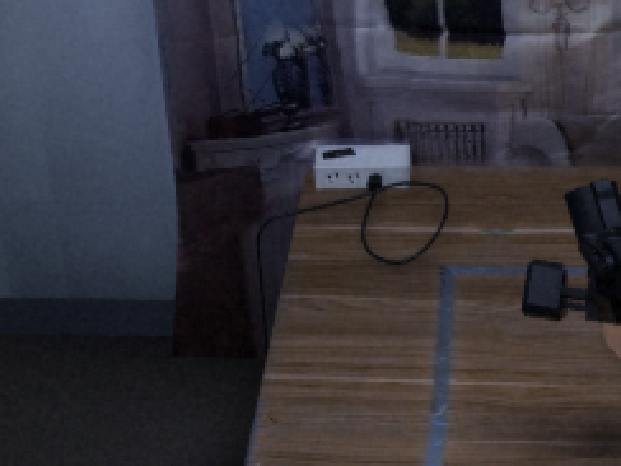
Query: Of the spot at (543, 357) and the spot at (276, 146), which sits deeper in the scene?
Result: spot at (276, 146)
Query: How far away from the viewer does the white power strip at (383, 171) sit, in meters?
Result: 2.48
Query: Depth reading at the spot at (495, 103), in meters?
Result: 2.46
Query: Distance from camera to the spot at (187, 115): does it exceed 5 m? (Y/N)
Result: N.
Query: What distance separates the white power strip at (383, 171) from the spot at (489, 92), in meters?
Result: 0.19
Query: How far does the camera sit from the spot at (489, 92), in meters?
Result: 2.44
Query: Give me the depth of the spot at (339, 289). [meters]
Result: 2.29
